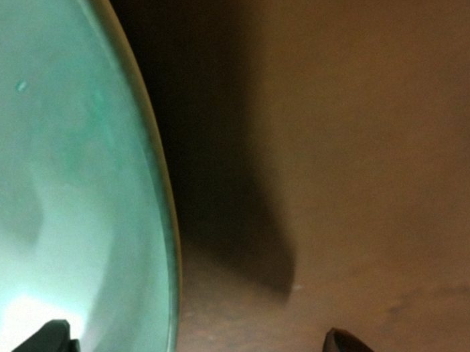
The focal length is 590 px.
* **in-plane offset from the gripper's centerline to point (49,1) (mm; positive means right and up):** [-23, 55]
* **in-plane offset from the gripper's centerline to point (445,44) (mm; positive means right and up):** [34, 51]
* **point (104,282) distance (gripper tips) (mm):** 28
